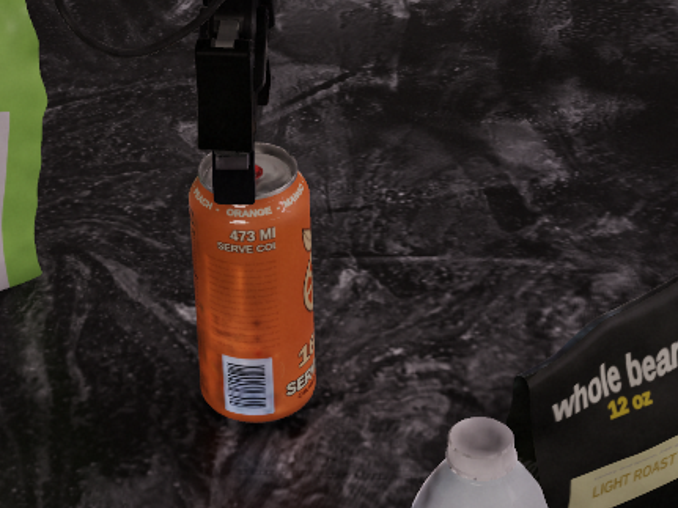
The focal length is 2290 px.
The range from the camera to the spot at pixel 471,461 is 97 centimeters.
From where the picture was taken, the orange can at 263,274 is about 124 centimeters away.
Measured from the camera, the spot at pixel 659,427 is 118 centimeters away.
